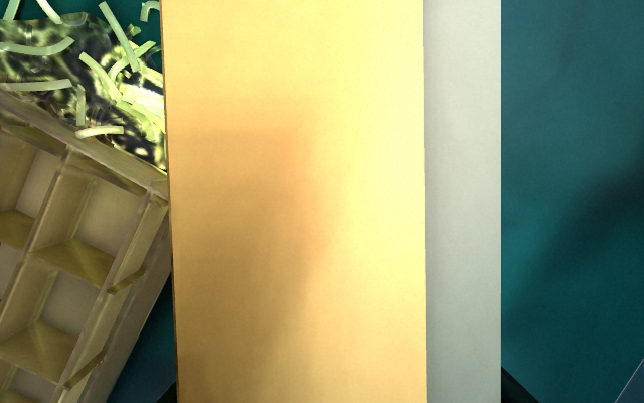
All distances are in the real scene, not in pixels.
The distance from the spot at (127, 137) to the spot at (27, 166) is 94mm.
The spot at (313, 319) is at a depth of 64mm.
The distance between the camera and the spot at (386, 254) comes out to 63mm.
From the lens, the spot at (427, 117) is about 65mm away.
